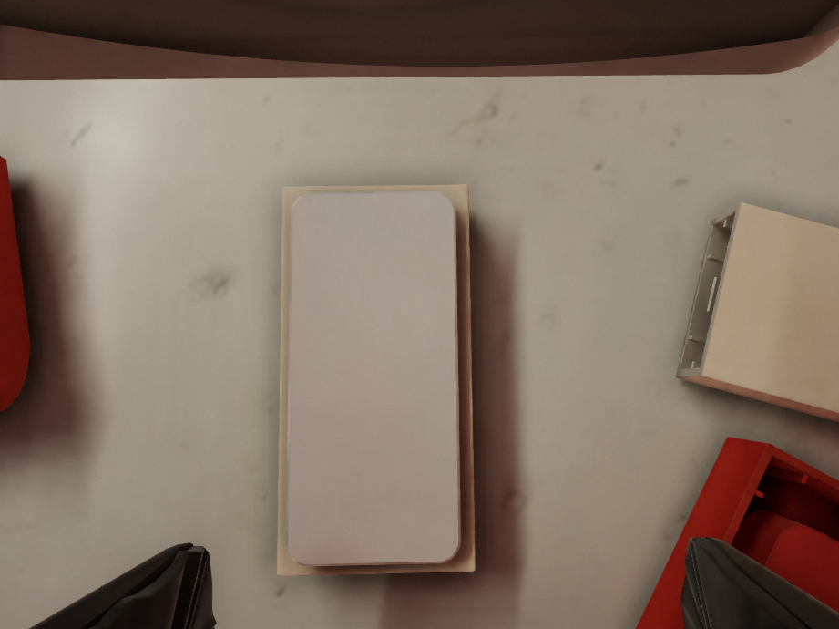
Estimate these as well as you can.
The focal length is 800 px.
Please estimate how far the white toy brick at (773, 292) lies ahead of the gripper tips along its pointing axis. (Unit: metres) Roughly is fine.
Approx. 0.05 m
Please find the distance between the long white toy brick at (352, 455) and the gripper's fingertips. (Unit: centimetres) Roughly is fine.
Approx. 3 cm
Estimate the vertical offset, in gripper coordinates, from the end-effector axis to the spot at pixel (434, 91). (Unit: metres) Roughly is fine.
Up 0.05 m
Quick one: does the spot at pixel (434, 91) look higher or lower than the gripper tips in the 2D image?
Higher
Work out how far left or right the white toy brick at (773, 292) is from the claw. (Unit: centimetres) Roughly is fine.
Right 6 cm
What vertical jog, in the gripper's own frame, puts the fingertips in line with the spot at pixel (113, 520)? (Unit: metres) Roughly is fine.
Down 0.02 m
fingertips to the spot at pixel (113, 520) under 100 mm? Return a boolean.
True
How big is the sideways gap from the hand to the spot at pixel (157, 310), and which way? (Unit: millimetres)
Left 57 mm
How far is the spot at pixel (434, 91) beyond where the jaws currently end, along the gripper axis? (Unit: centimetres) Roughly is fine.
Approx. 8 cm
